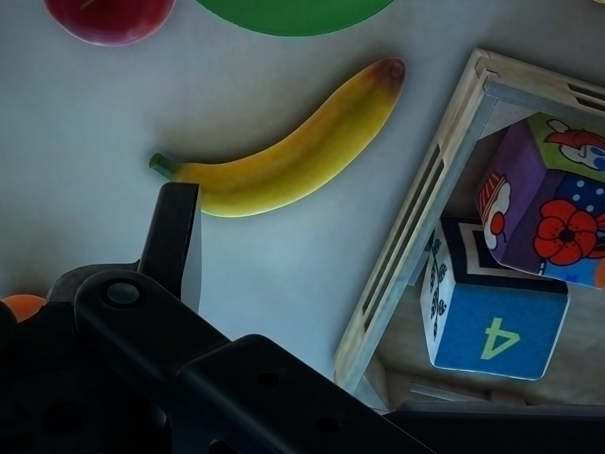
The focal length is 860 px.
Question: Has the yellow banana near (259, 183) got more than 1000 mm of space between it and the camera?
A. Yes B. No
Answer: B

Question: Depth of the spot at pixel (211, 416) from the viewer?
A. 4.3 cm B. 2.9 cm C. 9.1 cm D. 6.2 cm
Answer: C

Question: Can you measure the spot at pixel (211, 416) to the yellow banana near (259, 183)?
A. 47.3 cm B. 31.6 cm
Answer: A

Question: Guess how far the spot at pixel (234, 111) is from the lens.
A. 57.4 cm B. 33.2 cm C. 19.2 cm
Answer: A

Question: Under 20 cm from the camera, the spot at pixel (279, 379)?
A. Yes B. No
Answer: A

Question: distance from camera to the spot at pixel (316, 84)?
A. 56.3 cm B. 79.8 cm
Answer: A

